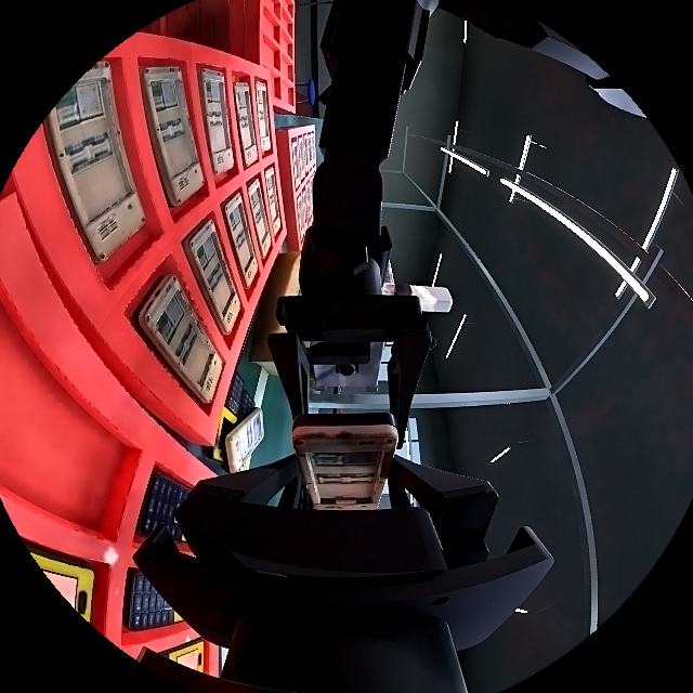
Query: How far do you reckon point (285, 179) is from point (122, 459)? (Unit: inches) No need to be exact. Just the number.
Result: 22
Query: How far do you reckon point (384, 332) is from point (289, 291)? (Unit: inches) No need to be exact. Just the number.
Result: 11
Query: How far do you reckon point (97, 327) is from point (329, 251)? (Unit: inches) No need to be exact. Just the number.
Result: 6
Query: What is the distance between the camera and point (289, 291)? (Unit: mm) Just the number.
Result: 406
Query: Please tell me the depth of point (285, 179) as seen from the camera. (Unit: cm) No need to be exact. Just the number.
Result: 46
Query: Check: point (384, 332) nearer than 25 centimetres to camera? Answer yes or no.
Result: Yes.
